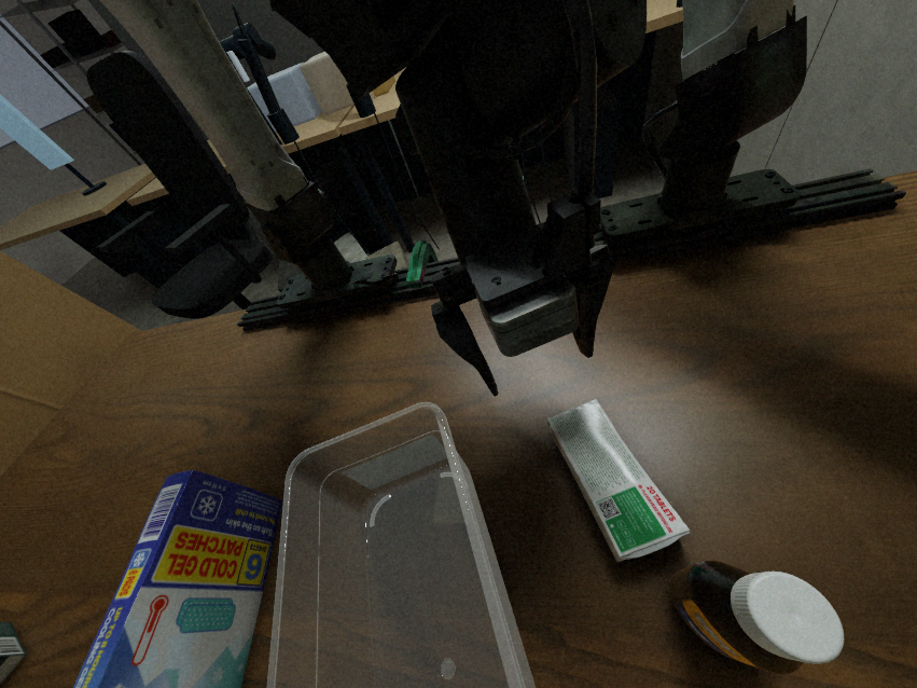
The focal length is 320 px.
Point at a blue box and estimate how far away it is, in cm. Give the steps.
Pixel: (200, 603)
Opposite edges: (103, 618), (242, 681)
Size in the image = sqrt((242 - 103)^2 + (681 - 618)^2) = 153 px
Actual size: about 11.6 cm
Distance = focal length * actual size / size in the image = 320 * 11.6 / 153 = 24.3 cm
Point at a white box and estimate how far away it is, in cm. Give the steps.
Pixel: (608, 493)
Opposite edges: (583, 495), (639, 465)
Size in the image = sqrt((639 - 583)^2 + (495 - 465)^2) = 64 px
Actual size: about 5.2 cm
Distance = focal length * actual size / size in the image = 320 * 5.2 / 64 = 26.0 cm
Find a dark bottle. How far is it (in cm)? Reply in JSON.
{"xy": [716, 616], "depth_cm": 16.2}
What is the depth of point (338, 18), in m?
0.148
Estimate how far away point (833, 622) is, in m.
0.125
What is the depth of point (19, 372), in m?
0.546
